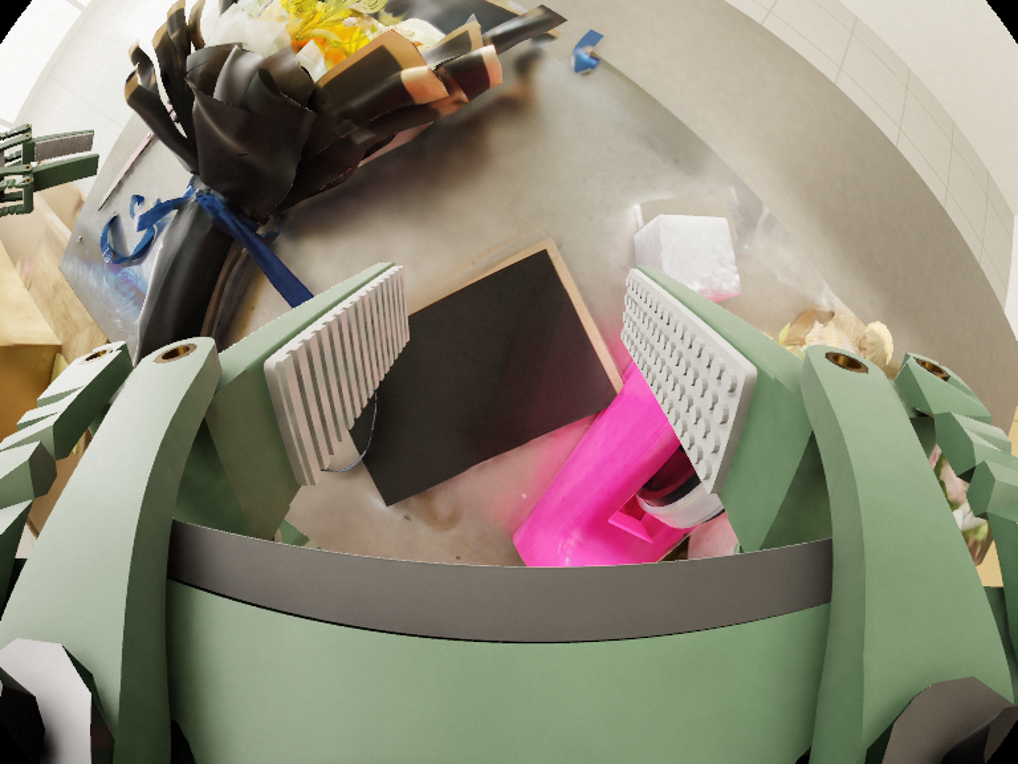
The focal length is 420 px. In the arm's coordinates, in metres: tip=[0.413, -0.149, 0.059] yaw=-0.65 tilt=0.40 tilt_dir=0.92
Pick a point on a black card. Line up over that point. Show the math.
Black card: pixel (507, 381)
Spot straight below the gripper: (517, 332)
Error right in the image ≈ -0.006 m
Error up in the image ≈ -0.032 m
Image right, in the arm's axes = (cos(yaw), sin(yaw)) = (cos(-0.65), sin(-0.65)) = (0.796, -0.605)
Image up, in the arm's axes = (-sin(yaw), cos(yaw)) = (0.605, 0.796)
Move = error right * image right + error up * image up = -0.006 * (0.796, -0.605) + (-0.032) * (0.605, 0.796) = (-0.024, -0.022) m
Goal = tip + move = (0.413, -0.149) + (-0.024, -0.022) = (0.389, -0.171) m
Distance to move = sqrt((-0.024)^2 + (-0.022)^2) = 0.033 m
Lined up before the move (within 0.02 m)? 0.033 >= 0.02, so no
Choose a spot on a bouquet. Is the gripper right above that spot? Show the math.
Bouquet: pixel (366, 77)
Spot straight below the gripper: (517, 332)
Error right in the image ≈ -0.072 m
Error up in the image ≈ 0.118 m
Image right, in the arm's axes = (cos(yaw), sin(yaw)) = (cos(-0.65), sin(-0.65)) = (0.796, -0.605)
Image up, in the arm's axes = (-sin(yaw), cos(yaw)) = (0.605, 0.796)
Move = error right * image right + error up * image up = -0.072 * (0.796, -0.605) + 0.118 * (0.605, 0.796) = (0.014, 0.137) m
Goal = tip + move = (0.413, -0.149) + (0.014, 0.137) = (0.427, -0.012) m
Distance to move = sqrt(0.014^2 + 0.137^2) = 0.138 m
Lined up (within 0.02 m)? 0.138 >= 0.02, so no
